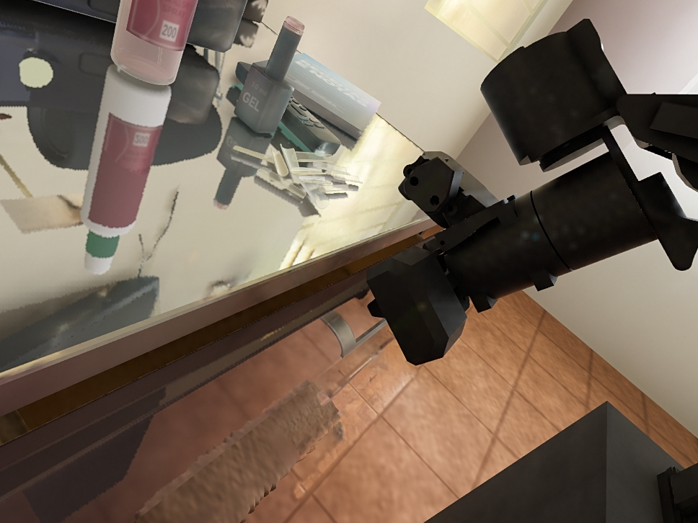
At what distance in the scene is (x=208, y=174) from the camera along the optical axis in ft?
0.866

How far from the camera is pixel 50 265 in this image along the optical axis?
16.0 cm

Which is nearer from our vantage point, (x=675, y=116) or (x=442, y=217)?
(x=675, y=116)

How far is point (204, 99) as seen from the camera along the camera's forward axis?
34.9 cm

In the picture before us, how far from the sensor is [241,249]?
225mm

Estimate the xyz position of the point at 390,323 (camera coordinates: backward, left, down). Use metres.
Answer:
(-0.227, -0.023, 0.035)

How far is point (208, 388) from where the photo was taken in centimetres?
19.8

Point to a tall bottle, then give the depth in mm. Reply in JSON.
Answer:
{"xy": [152, 60], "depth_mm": 300}

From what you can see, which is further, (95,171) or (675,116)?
(95,171)

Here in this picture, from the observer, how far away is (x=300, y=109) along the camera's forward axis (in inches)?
15.39

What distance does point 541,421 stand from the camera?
1.724m

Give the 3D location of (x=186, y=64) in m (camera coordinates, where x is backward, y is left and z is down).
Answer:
(-0.387, 0.156, -0.189)

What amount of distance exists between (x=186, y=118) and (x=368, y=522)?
106.9cm

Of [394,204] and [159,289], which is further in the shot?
[394,204]

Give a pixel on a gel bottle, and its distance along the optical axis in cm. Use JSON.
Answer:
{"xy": [267, 106], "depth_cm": 33.3}

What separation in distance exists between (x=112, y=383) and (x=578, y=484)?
345 millimetres

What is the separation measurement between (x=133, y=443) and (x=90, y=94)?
8.73 inches

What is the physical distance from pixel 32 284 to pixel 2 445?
55mm

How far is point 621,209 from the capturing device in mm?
210
